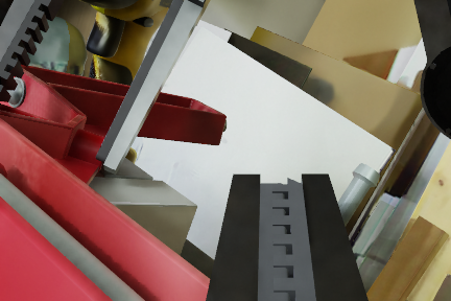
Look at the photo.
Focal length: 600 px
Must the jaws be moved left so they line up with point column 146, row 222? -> yes
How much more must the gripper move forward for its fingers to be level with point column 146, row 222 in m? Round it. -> 0.08 m
